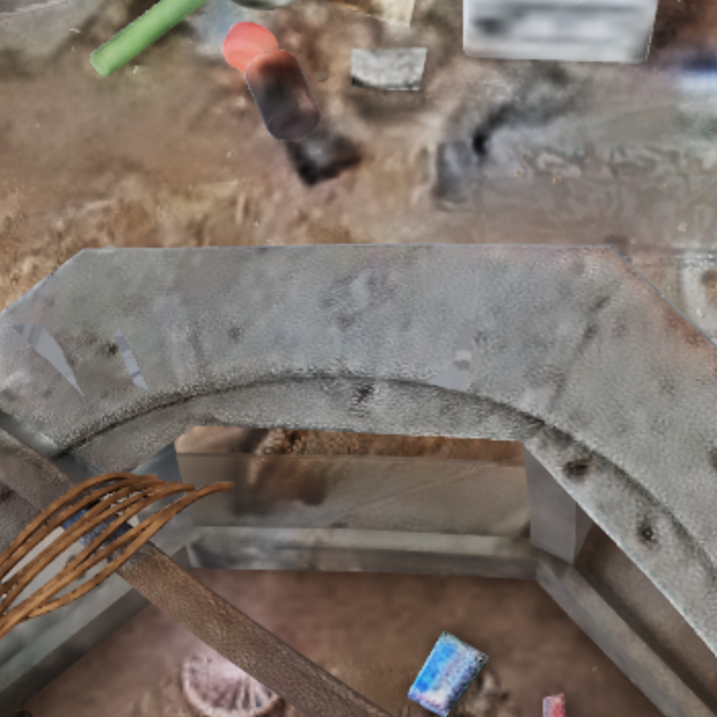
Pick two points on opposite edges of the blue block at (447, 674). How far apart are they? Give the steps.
Real size ≈ 3.7 cm
Opposite edges: (428, 708), (466, 644)
Size in the image = √((466 − 428)² + (708 − 644)²) = 74 px
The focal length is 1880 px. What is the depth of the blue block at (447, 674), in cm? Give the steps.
Depth = focal length × real size / size in the image = 1880 × 3.7 / 74 = 94.0 cm
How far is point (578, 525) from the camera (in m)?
0.865
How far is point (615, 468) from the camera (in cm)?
62.3
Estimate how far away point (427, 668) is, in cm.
92.9
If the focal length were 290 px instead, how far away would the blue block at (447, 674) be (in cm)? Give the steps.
Depth = focal length × real size / size in the image = 290 × 3.7 / 74 = 14.5 cm
